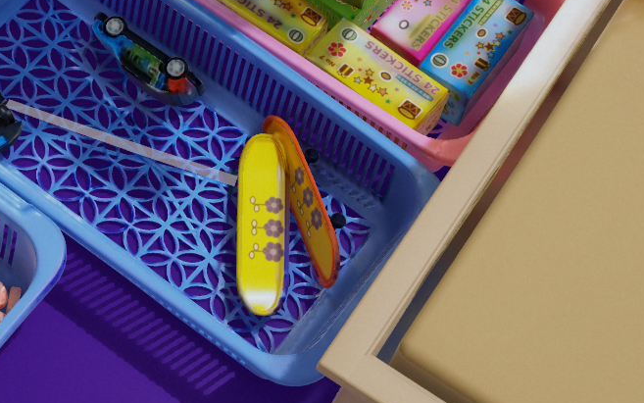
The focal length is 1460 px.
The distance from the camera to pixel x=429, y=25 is 74.5 cm.
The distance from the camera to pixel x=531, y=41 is 78.6 cm.
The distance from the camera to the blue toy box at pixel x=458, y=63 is 73.7 cm.
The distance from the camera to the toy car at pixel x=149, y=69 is 71.9 cm.
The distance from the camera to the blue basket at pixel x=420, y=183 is 69.3 cm.
